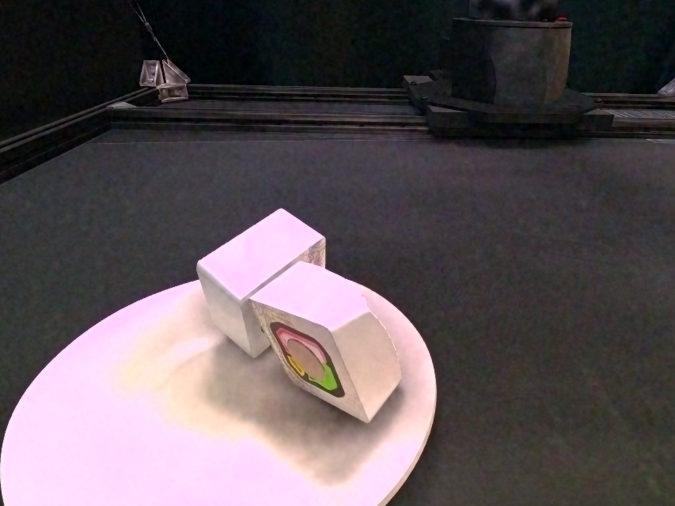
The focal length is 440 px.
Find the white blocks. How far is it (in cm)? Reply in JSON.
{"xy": [331, 330], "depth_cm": 10.9}
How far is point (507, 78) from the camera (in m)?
0.433
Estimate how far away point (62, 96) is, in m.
0.412
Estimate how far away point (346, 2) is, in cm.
59.6
